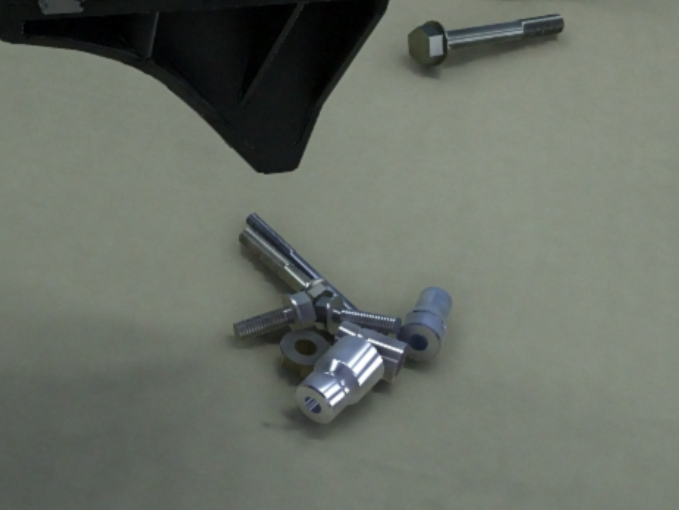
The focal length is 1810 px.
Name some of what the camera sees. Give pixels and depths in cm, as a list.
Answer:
- silver socket [336,375]: 52.2 cm
- short silver flange bolt [294,308]: 54.5 cm
- long bolt [427,49]: 66.9 cm
- thick silver bolt [276,258]: 56.8 cm

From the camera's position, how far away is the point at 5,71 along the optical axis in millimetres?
626

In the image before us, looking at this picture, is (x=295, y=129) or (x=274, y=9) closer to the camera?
(x=274, y=9)

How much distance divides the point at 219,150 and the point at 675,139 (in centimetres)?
17.6

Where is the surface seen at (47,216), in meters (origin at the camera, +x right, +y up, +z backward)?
(-0.092, 0.012, -0.573)

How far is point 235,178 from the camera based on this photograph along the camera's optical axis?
1.990 ft

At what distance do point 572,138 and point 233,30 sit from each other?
231 millimetres

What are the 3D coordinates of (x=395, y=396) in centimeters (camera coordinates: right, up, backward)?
(1.7, -4.2, -54.2)

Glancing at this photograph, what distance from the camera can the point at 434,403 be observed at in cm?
54.3

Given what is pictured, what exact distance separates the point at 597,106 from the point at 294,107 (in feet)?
0.72

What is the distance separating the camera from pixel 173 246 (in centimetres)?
57.4

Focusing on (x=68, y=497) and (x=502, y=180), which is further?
(x=502, y=180)

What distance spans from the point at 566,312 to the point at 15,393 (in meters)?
0.18

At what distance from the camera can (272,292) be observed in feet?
1.86

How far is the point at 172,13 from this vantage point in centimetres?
45.0

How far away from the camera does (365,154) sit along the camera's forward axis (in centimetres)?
63.1

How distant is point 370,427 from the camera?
53.0cm

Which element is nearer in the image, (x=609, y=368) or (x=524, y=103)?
(x=609, y=368)
